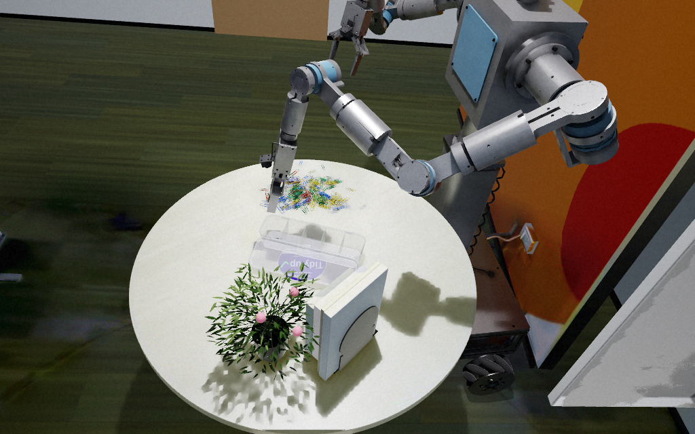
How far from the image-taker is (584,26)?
1050mm

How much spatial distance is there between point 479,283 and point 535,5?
1.040m

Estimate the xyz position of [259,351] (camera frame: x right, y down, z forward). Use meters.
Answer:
(-0.169, 0.259, 0.924)

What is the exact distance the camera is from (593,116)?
86.3 centimetres

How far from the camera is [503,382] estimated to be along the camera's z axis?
5.941 feet

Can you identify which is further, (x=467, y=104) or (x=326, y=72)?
(x=467, y=104)

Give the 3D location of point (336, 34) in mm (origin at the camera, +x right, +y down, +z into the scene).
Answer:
(-37, -606, 1590)

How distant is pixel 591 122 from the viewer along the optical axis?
2.893 feet

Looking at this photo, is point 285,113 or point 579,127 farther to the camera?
point 285,113

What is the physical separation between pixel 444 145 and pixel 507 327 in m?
0.698

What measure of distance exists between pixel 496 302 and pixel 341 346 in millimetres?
960

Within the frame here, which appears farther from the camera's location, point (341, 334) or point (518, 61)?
point (518, 61)

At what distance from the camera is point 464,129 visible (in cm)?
136.8

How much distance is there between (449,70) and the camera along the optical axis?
4.447ft

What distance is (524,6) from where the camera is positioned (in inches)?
42.54

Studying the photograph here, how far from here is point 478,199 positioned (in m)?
1.485

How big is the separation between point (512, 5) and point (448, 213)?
634 mm

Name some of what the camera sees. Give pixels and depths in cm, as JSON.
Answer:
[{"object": "bookend", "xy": [350, 348], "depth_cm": 104.4}, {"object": "book", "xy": [344, 308], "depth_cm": 90.2}]
